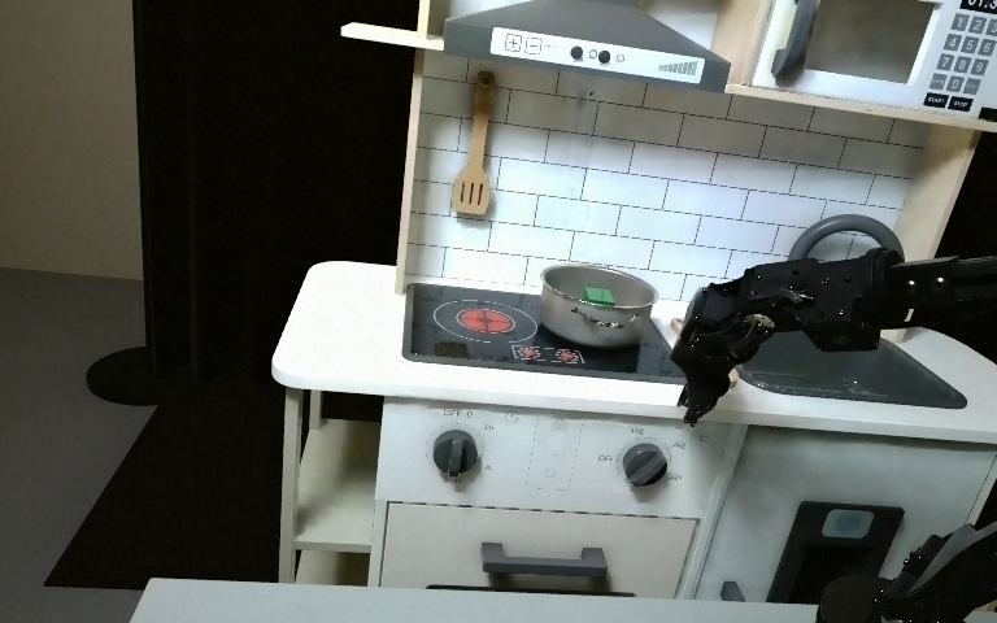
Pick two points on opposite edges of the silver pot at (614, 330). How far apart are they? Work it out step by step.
Actual span ≈ 10.9 cm
Edges: (541, 298), (650, 316)
Apparent span = √((650 - 541)² + (316 - 298)²) = 110 px
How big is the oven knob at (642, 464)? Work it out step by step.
Actual span ≈ 3.9 cm
Edges: (625, 473), (664, 454)
Apparent span = √((664 - 625)² + (473 - 454)²) = 43 px
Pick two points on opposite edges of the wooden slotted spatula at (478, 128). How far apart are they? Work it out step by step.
Actual span ≈ 15.2 cm
Edges: (468, 212), (486, 70)
Apparent span = √((486 - 468)² + (212 - 70)²) = 143 px
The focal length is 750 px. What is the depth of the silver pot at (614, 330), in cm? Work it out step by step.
Depth = focal length · actual span / apparent span = 750 · 10.9 / 110 = 74.3 cm
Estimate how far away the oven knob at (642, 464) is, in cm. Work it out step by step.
Depth = focal length · actual span / apparent span = 750 · 3.9 / 43 = 68.0 cm
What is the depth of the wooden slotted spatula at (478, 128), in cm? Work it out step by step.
Depth = focal length · actual span / apparent span = 750 · 15.2 / 143 = 79.7 cm
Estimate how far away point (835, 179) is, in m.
0.878
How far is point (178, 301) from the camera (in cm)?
162.1
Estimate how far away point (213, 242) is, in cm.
154.7
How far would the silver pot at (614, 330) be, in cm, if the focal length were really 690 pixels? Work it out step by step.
Depth = focal length · actual span / apparent span = 690 · 10.9 / 110 = 68.4 cm
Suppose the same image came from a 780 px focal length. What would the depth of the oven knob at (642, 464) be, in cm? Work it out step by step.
Depth = focal length · actual span / apparent span = 780 · 3.9 / 43 = 70.7 cm
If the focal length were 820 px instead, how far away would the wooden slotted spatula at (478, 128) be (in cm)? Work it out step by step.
Depth = focal length · actual span / apparent span = 820 · 15.2 / 143 = 87.2 cm
